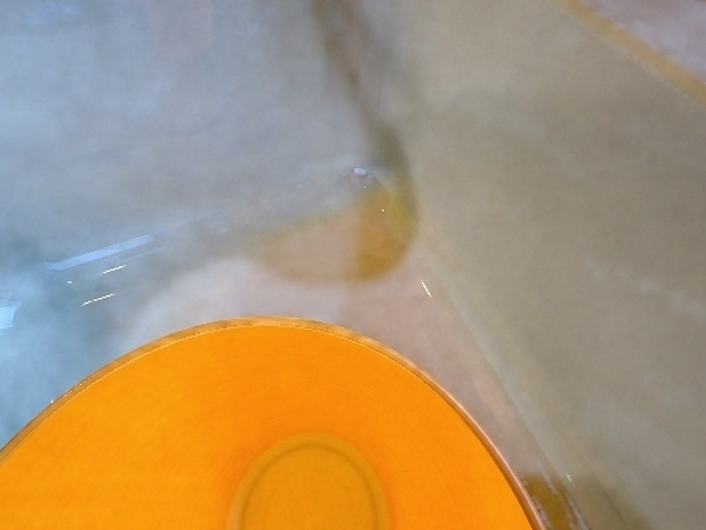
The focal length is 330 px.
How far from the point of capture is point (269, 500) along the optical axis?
0.107 metres

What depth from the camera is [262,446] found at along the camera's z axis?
0.364ft

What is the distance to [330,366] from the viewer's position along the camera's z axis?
63 millimetres

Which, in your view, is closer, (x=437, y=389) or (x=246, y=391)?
(x=437, y=389)

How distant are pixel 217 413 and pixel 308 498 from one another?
0.054m

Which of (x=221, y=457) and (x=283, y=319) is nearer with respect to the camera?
(x=283, y=319)

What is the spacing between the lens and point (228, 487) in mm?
103

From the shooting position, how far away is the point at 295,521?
0.340ft

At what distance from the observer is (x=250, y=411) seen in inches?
3.42

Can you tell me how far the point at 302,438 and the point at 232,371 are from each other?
0.064 metres

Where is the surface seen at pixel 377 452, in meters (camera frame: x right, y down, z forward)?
(0.007, 0.057, 0.100)

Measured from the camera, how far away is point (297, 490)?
0.108 metres

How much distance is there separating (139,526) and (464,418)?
7.4cm

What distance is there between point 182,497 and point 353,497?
2.09 inches

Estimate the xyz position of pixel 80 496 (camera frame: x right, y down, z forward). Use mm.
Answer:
(-46, 39, 54)

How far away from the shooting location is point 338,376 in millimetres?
67

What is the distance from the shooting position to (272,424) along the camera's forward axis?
10.1cm

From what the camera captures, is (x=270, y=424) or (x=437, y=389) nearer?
(x=437, y=389)

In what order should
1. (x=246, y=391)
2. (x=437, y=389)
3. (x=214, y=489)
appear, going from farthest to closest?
(x=214, y=489) > (x=246, y=391) > (x=437, y=389)

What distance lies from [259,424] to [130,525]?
3.6 cm

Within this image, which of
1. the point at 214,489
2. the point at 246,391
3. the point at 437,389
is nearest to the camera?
the point at 437,389

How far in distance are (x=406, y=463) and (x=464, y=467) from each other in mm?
34

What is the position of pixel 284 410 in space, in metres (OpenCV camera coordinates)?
(-0.020, 0.042, 0.095)
